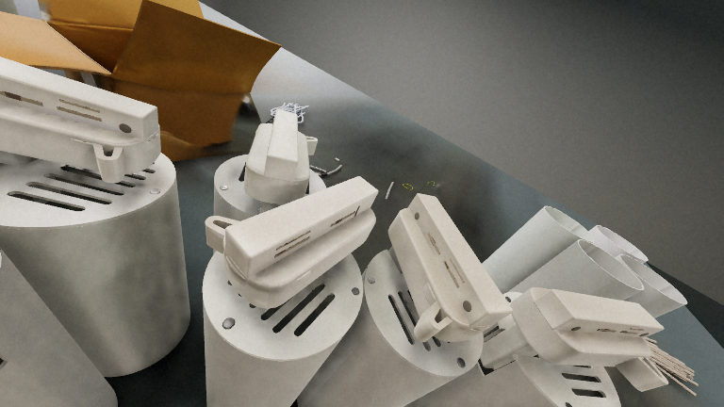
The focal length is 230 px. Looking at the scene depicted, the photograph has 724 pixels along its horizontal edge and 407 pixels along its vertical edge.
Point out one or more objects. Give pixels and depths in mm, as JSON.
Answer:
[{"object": "lamp", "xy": [256, 332], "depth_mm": 102}]

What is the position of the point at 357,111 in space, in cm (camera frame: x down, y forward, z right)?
(-45.0, 113.8, -2.1)

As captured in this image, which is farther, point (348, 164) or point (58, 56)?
point (348, 164)

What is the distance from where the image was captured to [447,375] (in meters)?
0.118

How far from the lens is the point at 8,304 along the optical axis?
0.088m

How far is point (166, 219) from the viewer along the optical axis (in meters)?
0.148

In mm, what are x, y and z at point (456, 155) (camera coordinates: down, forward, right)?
(-245, 1197, 488)

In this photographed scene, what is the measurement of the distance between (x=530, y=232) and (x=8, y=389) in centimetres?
54.0

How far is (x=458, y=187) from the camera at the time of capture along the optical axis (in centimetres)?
86.4

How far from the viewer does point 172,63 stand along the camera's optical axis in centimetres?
33.1

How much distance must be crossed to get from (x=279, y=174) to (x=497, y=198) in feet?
3.283

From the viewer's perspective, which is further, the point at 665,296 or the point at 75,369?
the point at 665,296

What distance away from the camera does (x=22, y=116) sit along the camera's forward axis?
0.327ft

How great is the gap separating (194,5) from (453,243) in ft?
2.556

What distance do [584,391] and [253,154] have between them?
280mm

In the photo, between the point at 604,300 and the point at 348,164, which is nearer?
the point at 604,300

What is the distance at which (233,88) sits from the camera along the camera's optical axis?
1.472ft

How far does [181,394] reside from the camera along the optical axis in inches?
8.40
